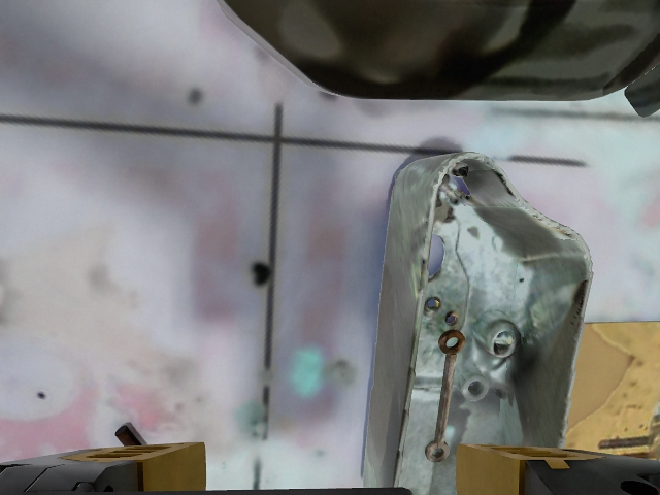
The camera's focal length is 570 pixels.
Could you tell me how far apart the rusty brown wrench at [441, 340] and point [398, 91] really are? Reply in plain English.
The actual distance between the rusty brown wrench at [441, 340] and point [398, 91] is close to 153 millimetres.
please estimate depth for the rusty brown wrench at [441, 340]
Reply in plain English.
The distance from the camera to the rusty brown wrench at [441, 340] is 332 millimetres.
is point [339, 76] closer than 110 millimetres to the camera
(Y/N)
N
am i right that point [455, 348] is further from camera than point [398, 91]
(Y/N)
Y
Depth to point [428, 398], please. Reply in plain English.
The camera is separated from point [428, 398] by 357 millimetres.
